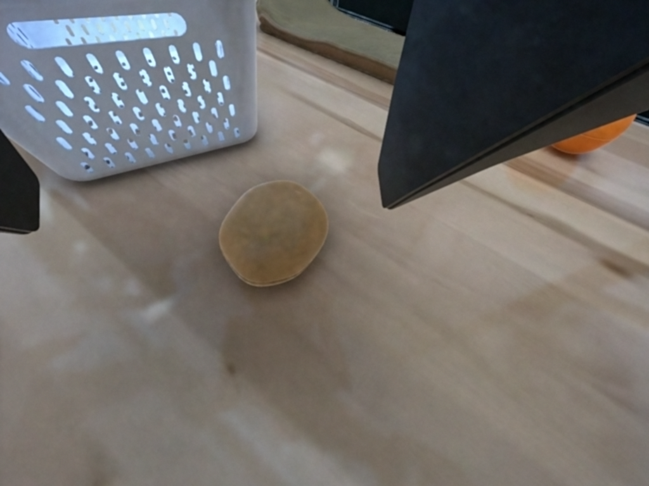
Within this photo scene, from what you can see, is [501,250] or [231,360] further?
[501,250]

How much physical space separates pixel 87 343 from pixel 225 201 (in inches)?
3.73

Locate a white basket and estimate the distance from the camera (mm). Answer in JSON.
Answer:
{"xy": [23, 39], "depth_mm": 187}

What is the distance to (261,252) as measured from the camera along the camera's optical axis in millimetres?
100

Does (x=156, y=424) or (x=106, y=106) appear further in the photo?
(x=106, y=106)

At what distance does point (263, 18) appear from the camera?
28.7 centimetres

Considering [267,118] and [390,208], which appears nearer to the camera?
[390,208]

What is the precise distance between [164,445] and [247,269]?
7.1cm

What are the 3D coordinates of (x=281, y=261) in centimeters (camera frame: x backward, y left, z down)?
(-10.5, 1.8, 0.8)

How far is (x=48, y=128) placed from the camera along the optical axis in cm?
12.0

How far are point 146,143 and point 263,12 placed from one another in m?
0.250

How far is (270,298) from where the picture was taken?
0.126 metres

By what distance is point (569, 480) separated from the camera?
98 mm

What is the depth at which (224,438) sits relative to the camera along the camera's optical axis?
0.312ft

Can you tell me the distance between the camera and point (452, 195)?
0.589 ft

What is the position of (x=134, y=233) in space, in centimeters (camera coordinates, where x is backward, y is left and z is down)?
(-13.9, 10.6, -0.5)

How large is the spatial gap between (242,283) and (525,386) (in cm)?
14.4

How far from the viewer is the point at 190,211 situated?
0.494ft
